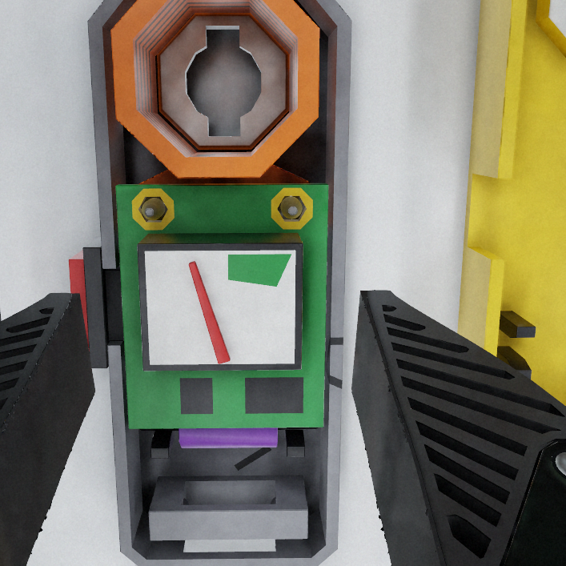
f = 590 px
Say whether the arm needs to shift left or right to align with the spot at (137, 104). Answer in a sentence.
For alignment with the spot at (137, 104), the direction of travel is left.

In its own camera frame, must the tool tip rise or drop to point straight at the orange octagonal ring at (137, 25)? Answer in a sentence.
To line up on the orange octagonal ring, the camera view shows the gripper should go up.

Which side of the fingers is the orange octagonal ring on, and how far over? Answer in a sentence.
Measured left/right from the fingertips, the orange octagonal ring sits 2.2 centimeters to the left.

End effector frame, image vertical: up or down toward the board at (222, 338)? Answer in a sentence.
Going by the hand-eye camera, the hand must shift toward the board down.

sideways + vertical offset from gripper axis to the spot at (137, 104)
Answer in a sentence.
The in-plane displacement from the gripper axis to the spot at (137, 104) amounts to 2.3 centimeters to the left and 4.0 centimeters up.

